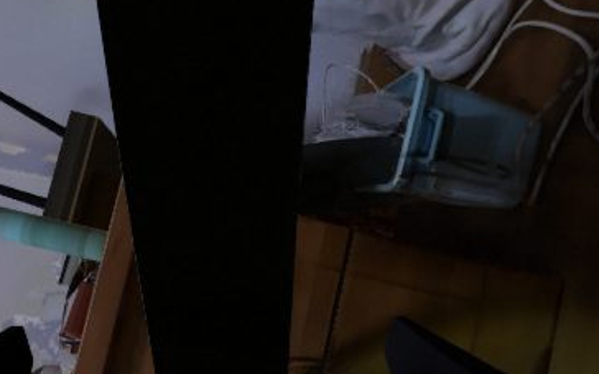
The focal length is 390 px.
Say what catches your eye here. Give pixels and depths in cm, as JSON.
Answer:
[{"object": "light blue plastic container", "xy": [484, 139], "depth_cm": 53.3}, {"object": "dark flat box", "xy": [68, 193], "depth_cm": 44.0}, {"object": "teal tube", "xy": [40, 228], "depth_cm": 34.3}]

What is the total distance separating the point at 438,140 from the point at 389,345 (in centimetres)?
41.9

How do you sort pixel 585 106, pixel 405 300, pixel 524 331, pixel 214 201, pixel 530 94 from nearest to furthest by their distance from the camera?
pixel 214 201 → pixel 405 300 → pixel 524 331 → pixel 585 106 → pixel 530 94

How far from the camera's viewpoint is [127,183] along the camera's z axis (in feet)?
0.311

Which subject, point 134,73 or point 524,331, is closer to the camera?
point 134,73

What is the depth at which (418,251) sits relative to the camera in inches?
16.82

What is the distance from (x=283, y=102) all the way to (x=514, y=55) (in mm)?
658

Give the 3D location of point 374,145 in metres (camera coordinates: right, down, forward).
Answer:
(0.098, -0.058, 0.623)

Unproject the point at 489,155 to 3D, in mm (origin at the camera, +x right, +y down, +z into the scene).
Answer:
(217, -34, 535)

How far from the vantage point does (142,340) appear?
1.144 feet

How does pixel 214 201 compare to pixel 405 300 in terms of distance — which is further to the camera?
pixel 405 300

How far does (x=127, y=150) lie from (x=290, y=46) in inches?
1.78

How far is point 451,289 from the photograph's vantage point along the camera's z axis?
431 mm

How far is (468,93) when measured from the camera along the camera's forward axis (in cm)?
53.0

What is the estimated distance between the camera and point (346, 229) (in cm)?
41.1

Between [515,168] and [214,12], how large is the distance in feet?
1.495

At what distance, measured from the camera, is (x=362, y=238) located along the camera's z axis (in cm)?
41.4

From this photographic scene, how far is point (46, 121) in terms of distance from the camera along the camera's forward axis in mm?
550
